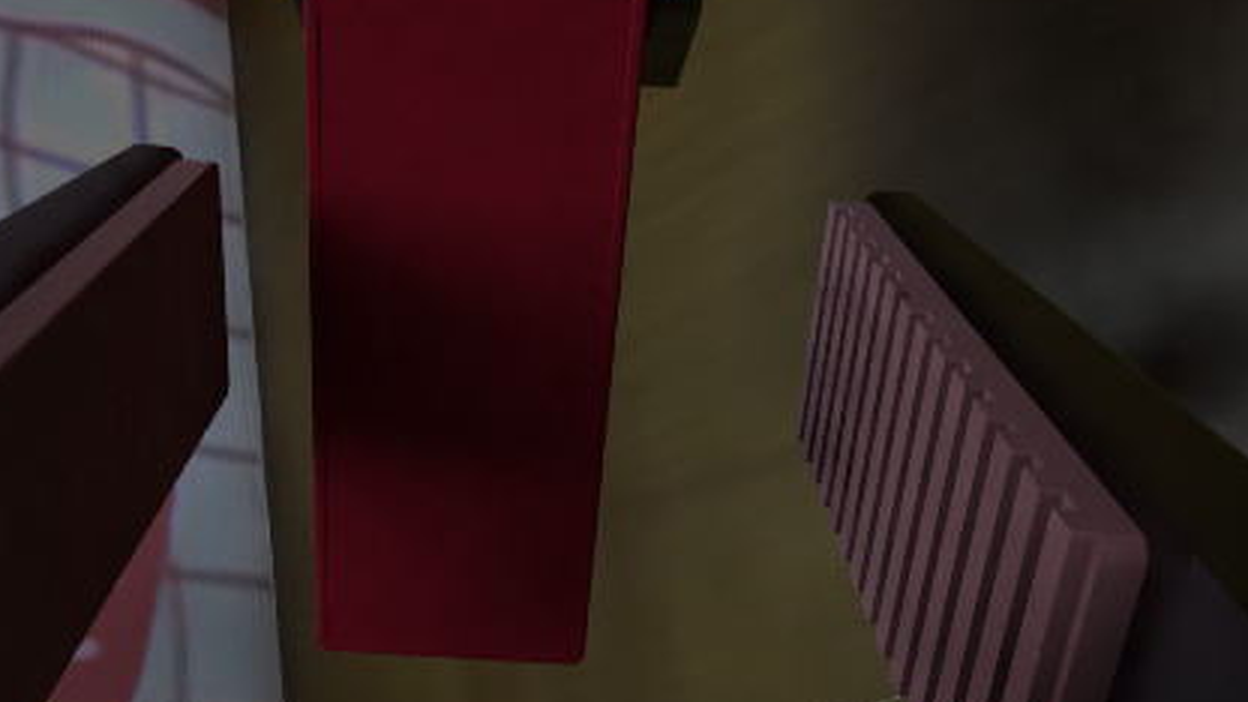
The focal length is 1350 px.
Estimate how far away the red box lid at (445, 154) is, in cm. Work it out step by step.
Actual size ≈ 2.4 cm
Edges: (306, 154), (633, 154)
Apparent size = 633 - 306 = 327 px
Distance = focal length × actual size / apparent size = 1350 × 2.4 / 327 = 9.9 cm
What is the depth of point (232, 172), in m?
0.44
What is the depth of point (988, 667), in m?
0.06
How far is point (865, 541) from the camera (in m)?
0.09
